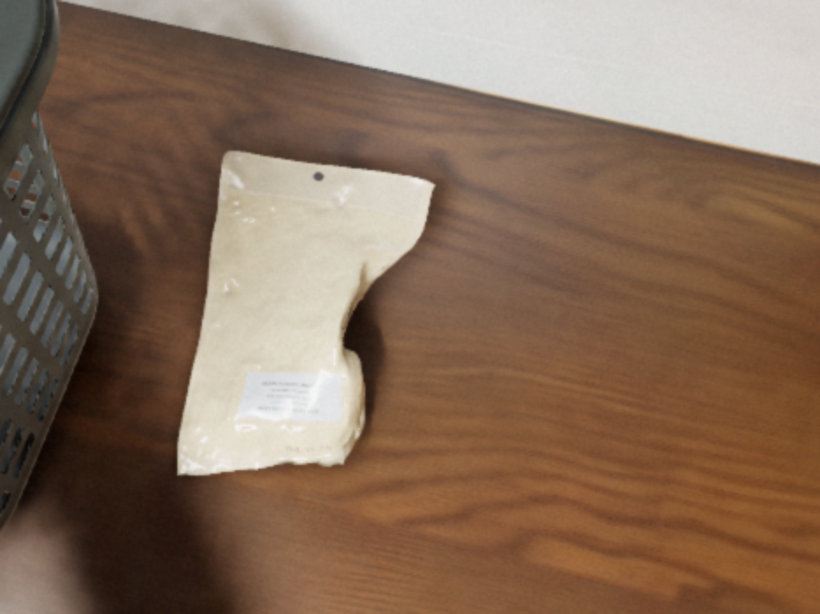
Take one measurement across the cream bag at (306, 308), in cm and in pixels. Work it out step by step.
Real span ~ 20.9 cm
Opposite edges: (282, 463), (329, 165)
Span in the image = sqrt((329 - 282)**2 + (463 - 165)**2) = 302 px
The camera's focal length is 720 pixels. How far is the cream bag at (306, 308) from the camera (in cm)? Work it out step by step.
Depth = focal length * real span / span in the image = 720 * 20.9 / 302 = 49.8 cm
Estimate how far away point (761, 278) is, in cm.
53.8
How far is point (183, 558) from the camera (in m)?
0.457
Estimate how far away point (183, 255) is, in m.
0.535
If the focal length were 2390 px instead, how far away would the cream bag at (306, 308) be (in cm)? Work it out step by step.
Depth = focal length * real span / span in the image = 2390 * 20.9 / 302 = 165.4 cm
